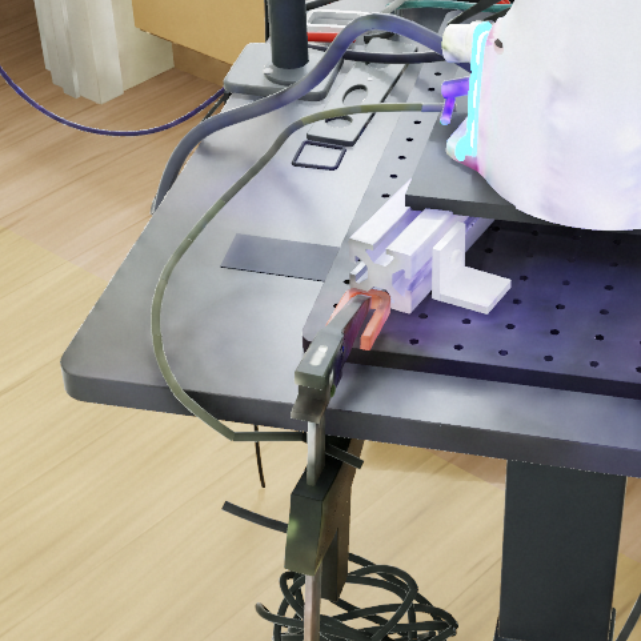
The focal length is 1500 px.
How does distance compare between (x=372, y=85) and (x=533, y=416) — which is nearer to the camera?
(x=533, y=416)

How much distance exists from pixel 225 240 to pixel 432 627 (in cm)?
28.5

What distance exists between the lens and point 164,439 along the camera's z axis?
6.459 ft

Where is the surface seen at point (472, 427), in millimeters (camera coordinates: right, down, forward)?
(81, 57, 799)

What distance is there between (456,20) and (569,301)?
26.9 centimetres

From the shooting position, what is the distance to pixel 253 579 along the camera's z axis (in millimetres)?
1752

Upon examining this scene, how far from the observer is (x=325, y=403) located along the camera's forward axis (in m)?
0.786

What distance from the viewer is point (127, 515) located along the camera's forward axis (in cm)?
185.2

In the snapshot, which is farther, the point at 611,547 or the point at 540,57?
the point at 611,547

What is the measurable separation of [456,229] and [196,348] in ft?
0.541

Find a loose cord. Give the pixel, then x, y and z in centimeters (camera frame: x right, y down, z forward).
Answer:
(327, 115), at (0.4, -12.8, 94.3)

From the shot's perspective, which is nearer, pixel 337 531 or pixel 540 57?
pixel 540 57

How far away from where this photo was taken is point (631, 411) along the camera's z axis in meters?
0.805

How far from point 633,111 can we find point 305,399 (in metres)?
0.235

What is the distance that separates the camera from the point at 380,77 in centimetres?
113.0

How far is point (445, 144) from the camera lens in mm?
921

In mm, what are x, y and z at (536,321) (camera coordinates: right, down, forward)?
(124, 1, 857)

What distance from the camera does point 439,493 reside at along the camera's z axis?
185.8cm
